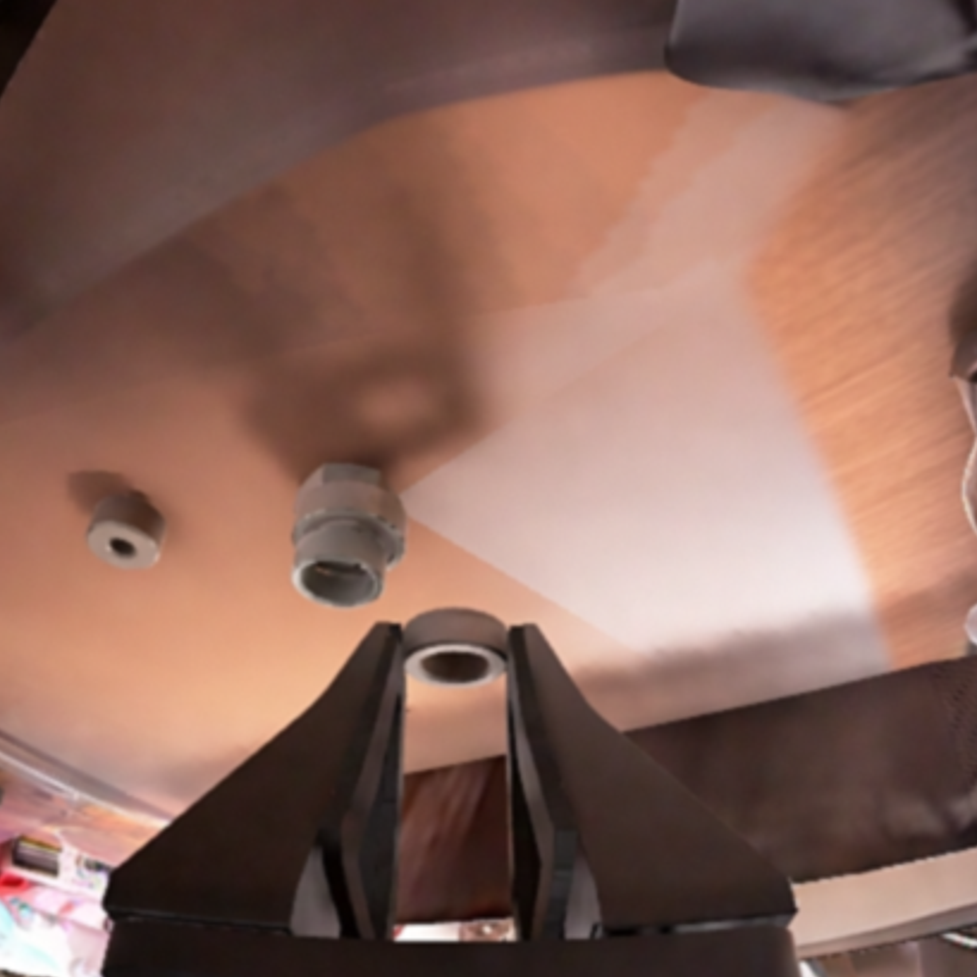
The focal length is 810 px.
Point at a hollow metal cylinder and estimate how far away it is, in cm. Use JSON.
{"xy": [385, 526], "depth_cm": 14.5}
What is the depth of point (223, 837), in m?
0.081
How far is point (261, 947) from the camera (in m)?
0.069
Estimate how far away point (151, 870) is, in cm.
7.5
